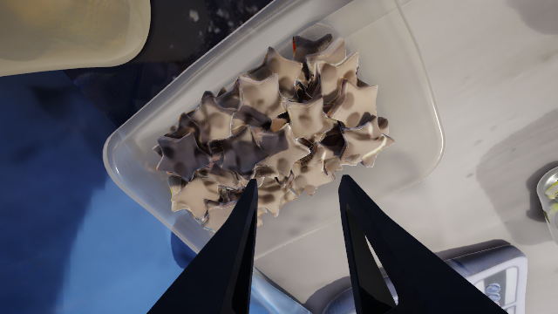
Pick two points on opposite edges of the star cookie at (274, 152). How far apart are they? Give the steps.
True size: about 3.1 cm
Edge pixels: (258, 165), (294, 137)
Apparent size = sqrt((294 - 258)^2 + (165 - 137)^2) = 46 px
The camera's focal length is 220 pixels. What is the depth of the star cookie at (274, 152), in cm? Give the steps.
Distance from the camera = focal length * true size / apparent size = 220 * 3.1 / 46 = 14.8 cm
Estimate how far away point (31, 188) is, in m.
0.123
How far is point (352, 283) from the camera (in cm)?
10.5
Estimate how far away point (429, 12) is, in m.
0.143
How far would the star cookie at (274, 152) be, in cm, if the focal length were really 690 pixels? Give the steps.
Distance from the camera = focal length * true size / apparent size = 690 * 3.1 / 46 = 46.5 cm
